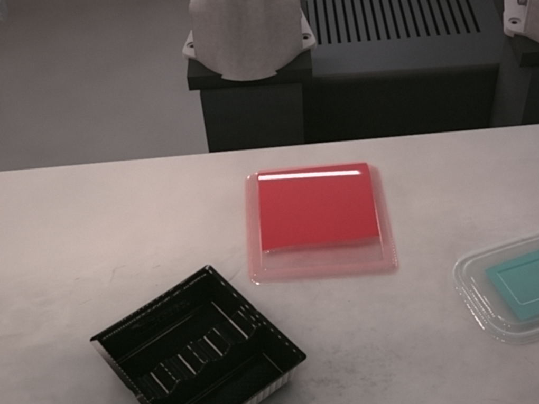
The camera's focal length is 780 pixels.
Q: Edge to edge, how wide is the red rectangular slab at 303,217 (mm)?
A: 161
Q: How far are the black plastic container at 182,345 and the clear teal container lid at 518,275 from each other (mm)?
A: 350
